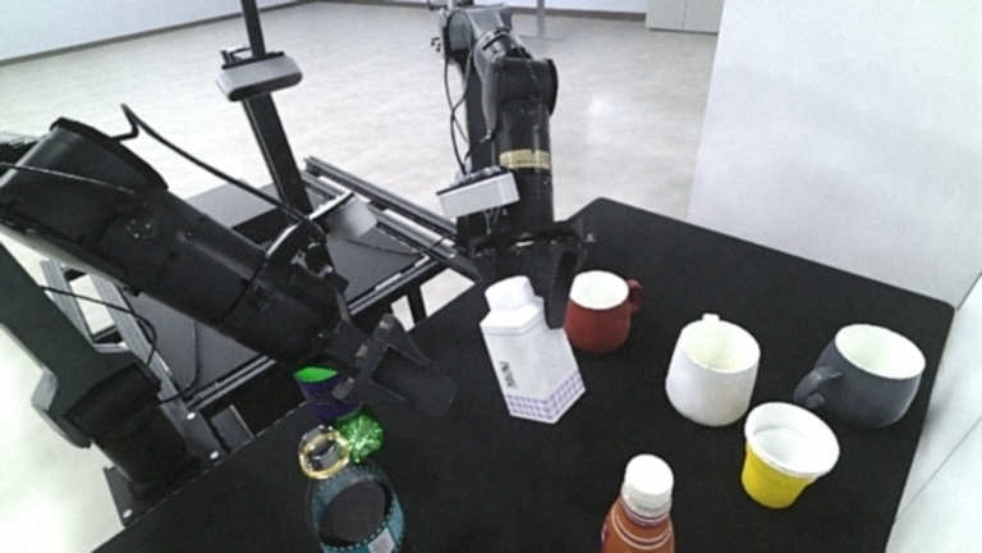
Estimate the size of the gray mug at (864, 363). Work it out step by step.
Physical size ≈ 11.4 cm
Endpoints: (845, 422), (876, 327)
Size in the image = √((876 - 845)² + (422 - 327)²) = 100 px
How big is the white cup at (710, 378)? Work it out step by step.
Physical size ≈ 12.1 cm
Endpoints: (699, 422), (726, 322)
Size in the image = √((726 - 699)² + (422 - 322)²) = 104 px
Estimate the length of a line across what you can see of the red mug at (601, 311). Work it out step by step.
Physical size ≈ 11.1 cm
Endpoints: (590, 351), (613, 275)
Size in the image = √((613 - 590)² + (351 - 275)²) = 79 px
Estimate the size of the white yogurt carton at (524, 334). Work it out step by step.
Physical size ≈ 13.4 cm
Endpoints: (506, 279), (554, 422)
Size in the image = √((554 - 506)² + (422 - 279)²) = 151 px
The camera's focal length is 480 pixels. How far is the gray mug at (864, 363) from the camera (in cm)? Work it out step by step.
Depth = focal length × physical size / size in the image = 480 × 11.4 / 100 = 54.7 cm
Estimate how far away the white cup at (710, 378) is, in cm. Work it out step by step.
Depth = focal length × physical size / size in the image = 480 × 12.1 / 104 = 55.8 cm
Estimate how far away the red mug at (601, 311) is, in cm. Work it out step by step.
Depth = focal length × physical size / size in the image = 480 × 11.1 / 79 = 67.4 cm
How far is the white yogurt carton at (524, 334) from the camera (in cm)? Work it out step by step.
Depth = focal length × physical size / size in the image = 480 × 13.4 / 151 = 42.6 cm
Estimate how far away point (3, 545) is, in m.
1.325
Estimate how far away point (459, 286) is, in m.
2.054
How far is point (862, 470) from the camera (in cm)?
50.8
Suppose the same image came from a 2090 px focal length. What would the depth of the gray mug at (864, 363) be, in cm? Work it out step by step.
Depth = focal length × physical size / size in the image = 2090 × 11.4 / 100 = 238.3 cm
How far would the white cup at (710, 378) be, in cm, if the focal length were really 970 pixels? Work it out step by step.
Depth = focal length × physical size / size in the image = 970 × 12.1 / 104 = 112.9 cm
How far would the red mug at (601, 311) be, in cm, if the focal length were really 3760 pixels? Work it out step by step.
Depth = focal length × physical size / size in the image = 3760 × 11.1 / 79 = 528.3 cm
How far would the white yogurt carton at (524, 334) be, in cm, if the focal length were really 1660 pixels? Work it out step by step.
Depth = focal length × physical size / size in the image = 1660 × 13.4 / 151 = 147.3 cm
